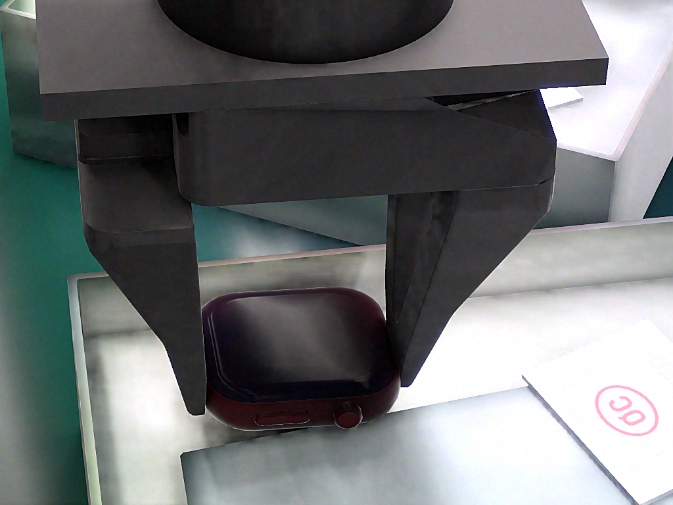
<question>Note to self: check how much farther point (303, 214) is from the camera than point (450, 238). I need it in m.</question>
<answer>About 0.162 m</answer>
<question>Find the depth of point (510, 352). I need it in m.</question>
<answer>About 0.462 m</answer>
<question>Is point (286, 287) at less than 1 m from the camera? (yes/no)</question>
<answer>Yes</answer>
<question>When you look at this picture and think about how far things are from the camera, which would you say is nearer, point (258, 323) or point (248, 255)?</question>
<answer>Point (258, 323)</answer>
